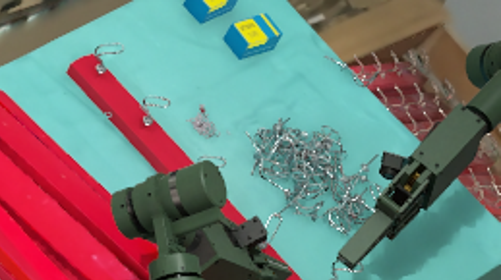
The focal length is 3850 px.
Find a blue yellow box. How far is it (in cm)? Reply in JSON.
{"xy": [260, 39], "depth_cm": 473.4}
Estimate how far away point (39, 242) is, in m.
4.40
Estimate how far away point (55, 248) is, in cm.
438.4
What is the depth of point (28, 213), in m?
4.39
